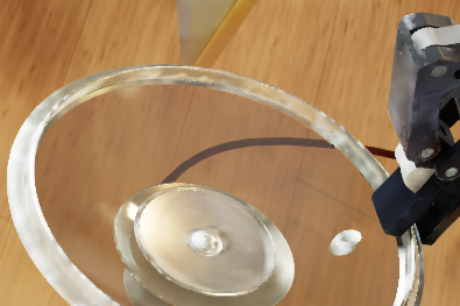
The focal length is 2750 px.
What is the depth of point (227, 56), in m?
2.993
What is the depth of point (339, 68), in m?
3.080
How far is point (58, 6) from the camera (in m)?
2.906
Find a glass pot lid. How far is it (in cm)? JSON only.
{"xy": [170, 226], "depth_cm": 109.6}
